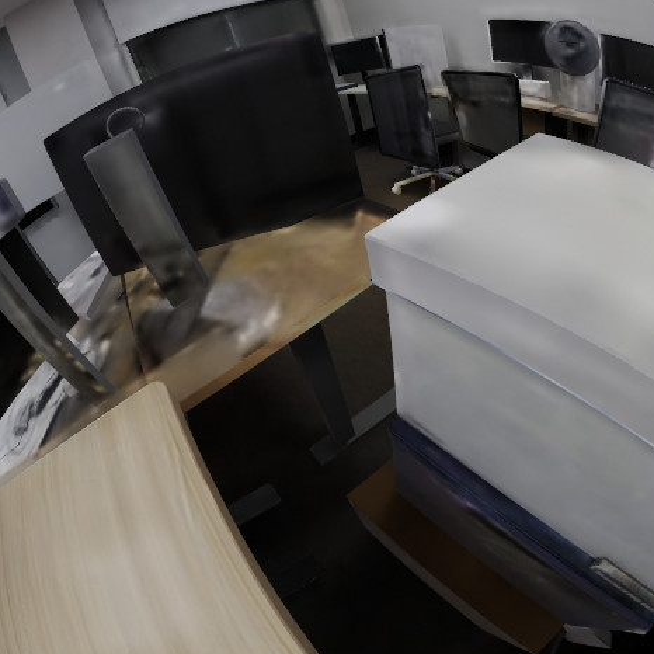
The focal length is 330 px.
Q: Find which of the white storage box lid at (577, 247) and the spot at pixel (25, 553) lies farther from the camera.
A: It would be the spot at pixel (25, 553).
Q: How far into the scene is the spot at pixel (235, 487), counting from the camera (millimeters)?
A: Estimated at 1065mm.
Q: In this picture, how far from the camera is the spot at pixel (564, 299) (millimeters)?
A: Maybe 138mm.
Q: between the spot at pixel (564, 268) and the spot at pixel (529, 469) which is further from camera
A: The farther one is the spot at pixel (529, 469).
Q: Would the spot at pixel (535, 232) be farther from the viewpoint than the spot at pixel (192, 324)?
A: no
